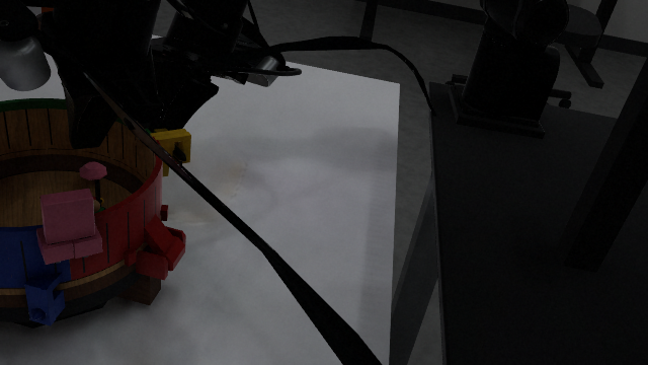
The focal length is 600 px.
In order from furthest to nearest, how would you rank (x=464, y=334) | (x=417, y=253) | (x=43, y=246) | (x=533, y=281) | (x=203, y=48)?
(x=417, y=253)
(x=203, y=48)
(x=533, y=281)
(x=464, y=334)
(x=43, y=246)

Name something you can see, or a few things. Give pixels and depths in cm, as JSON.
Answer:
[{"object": "blue panel", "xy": [16, 267], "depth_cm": 40.6}, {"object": "red curved panel", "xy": [126, 237], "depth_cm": 44.8}, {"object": "motorcycle", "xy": [93, 173], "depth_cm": 46.6}]

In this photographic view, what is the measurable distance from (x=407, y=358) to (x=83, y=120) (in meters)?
0.569

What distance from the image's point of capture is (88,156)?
22.49 inches

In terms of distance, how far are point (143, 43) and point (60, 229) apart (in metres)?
0.132

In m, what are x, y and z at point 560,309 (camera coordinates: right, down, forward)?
(0.184, 0.099, 0.463)

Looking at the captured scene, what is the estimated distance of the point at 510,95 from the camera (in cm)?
69.7

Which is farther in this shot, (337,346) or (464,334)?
(464,334)

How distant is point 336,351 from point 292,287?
1.60 inches

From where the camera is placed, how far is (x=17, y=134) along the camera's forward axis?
54.2 centimetres

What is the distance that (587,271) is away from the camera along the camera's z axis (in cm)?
51.0

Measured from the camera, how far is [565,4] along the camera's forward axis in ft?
2.073

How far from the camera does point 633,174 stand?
1.492ft

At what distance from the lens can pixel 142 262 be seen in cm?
47.2

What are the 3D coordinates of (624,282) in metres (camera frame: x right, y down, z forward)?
(0.254, 0.084, 0.505)

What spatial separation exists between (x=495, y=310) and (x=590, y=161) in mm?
315

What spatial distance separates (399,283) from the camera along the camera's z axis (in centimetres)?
78.9

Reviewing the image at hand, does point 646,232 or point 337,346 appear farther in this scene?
point 646,232
